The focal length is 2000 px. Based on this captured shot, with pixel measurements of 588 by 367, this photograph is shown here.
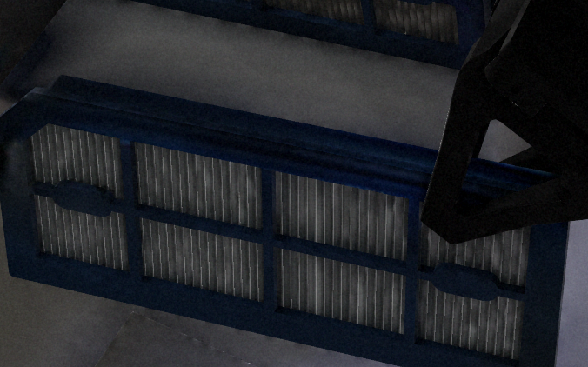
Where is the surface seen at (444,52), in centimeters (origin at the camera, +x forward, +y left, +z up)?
(82.1, -6.2, 5.4)

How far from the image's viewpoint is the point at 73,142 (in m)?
0.698

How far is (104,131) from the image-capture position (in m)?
0.684

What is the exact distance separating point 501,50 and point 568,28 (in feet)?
0.090

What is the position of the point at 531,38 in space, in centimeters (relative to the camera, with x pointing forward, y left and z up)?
(56.8, -6.7, 4.1)

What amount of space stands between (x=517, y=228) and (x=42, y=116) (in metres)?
0.170

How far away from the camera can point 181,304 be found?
0.720 m

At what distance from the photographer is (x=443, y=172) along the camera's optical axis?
2.085ft

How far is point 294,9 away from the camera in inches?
33.25

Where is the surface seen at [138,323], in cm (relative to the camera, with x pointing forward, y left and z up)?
(76.6, 5.9, -5.3)

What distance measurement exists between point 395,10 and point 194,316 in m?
0.172

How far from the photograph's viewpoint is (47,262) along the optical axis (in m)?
0.731

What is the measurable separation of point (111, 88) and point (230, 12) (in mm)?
168

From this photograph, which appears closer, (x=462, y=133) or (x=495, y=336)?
(x=462, y=133)

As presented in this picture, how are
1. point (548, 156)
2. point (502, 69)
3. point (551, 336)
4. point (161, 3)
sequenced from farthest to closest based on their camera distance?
point (161, 3), point (551, 336), point (548, 156), point (502, 69)

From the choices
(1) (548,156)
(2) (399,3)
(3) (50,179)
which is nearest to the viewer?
(1) (548,156)

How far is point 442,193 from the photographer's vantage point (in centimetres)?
64.2

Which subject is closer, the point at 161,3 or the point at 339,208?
the point at 339,208

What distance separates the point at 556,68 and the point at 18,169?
0.225 metres

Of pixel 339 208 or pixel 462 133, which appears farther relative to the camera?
pixel 339 208

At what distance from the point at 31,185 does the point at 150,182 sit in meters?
0.046

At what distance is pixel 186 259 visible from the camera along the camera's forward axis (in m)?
0.712

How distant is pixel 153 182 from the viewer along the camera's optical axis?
697 mm
